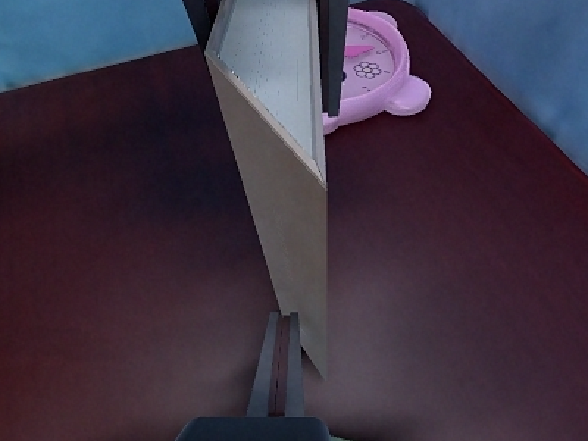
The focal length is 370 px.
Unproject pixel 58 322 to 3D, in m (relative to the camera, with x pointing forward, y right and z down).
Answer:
(0.251, -0.161, 0.070)

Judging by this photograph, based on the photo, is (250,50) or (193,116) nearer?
(250,50)

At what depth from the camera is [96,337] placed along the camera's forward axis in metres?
0.244

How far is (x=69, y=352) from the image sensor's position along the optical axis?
0.239 meters

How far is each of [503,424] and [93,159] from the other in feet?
1.216

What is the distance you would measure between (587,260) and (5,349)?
408 millimetres

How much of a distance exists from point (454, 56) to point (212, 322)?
370mm

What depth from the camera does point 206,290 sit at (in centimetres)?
26.1

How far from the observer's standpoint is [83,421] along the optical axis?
0.215 m

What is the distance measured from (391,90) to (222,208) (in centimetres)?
19.1

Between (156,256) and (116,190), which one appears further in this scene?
(116,190)

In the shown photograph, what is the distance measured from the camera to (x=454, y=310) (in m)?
0.245

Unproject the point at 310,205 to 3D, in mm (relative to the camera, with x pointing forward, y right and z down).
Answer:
(74, 3, -3)

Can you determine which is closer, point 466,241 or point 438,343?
point 438,343

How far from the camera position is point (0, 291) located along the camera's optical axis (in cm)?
26.6

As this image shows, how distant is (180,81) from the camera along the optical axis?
1.302ft

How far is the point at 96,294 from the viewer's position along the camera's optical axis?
0.262 m
